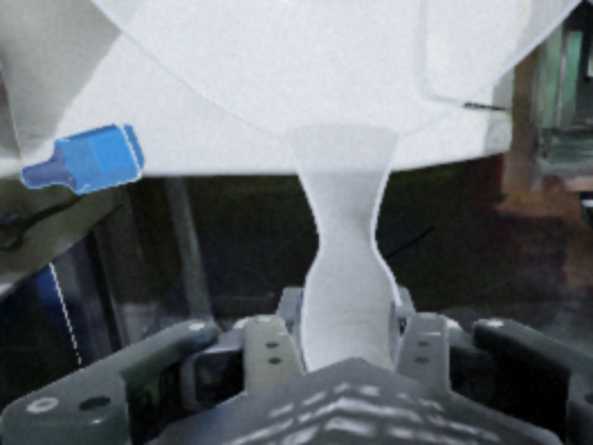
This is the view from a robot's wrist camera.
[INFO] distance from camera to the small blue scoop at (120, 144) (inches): 23.4
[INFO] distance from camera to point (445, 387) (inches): 4.0
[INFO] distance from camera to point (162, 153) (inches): 23.3
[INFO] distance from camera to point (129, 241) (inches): 63.4
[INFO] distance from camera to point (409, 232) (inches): 62.6
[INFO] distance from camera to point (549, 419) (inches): 4.9
